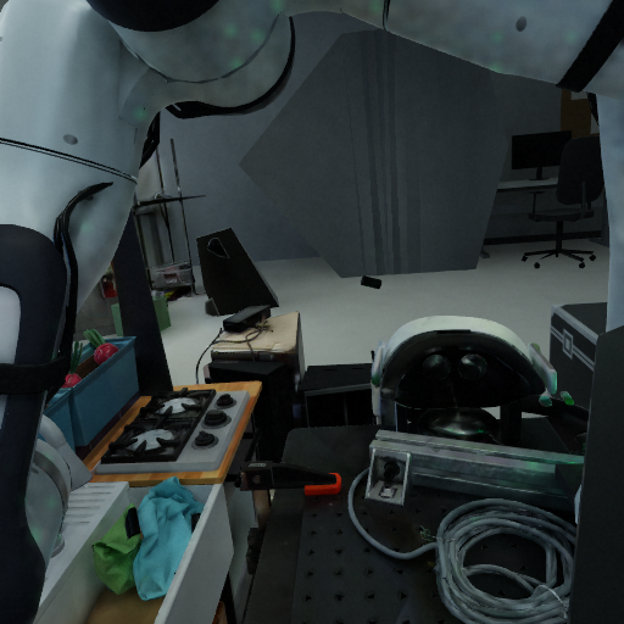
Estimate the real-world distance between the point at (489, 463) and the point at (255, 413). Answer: About 120.7 centimetres apart.
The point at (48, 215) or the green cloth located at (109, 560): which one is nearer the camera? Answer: The point at (48, 215) is in front.
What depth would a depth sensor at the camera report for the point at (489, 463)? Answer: I'd say 49.8 centimetres.
